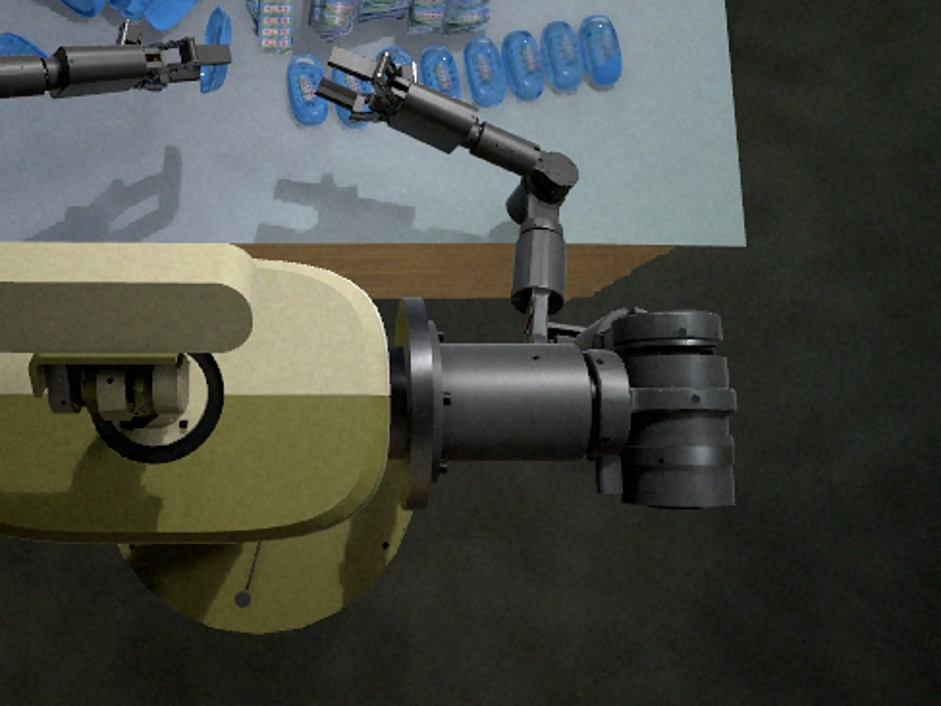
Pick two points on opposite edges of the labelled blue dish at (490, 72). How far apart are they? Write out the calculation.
Actual size ≈ 11.1 cm
Opposite edges: (477, 36), (491, 107)
Size in the image = sqrt((491 - 477)^2 + (107 - 36)^2) = 72 px
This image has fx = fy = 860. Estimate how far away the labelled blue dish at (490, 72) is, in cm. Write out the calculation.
Distance = focal length * actual size / size in the image = 860 * 11.1 / 72 = 132.6 cm
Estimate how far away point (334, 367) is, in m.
0.588
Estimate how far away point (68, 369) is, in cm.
45.8
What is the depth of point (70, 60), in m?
0.966
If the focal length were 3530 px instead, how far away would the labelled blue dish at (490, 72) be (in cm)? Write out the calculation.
Distance = focal length * actual size / size in the image = 3530 * 11.1 / 72 = 544.2 cm
